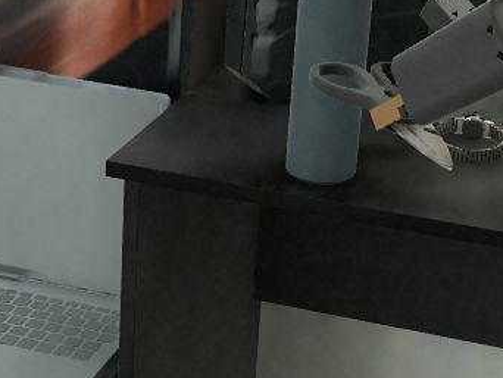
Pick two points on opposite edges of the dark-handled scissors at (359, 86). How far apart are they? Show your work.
True span ≈ 5.6 cm
Endpoints: (313, 86), (393, 86)
Apparent span = 393 - 313 = 80 px
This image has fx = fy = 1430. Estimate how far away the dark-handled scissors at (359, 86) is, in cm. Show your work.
Distance from the camera = focal length · true span / apparent span = 1430 · 5.6 / 80 = 100.1 cm
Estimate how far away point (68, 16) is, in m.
1.419
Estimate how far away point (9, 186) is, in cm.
148.0
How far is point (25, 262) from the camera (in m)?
1.505
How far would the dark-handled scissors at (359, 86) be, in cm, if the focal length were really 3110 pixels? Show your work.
Distance from the camera = focal length · true span / apparent span = 3110 · 5.6 / 80 = 217.7 cm
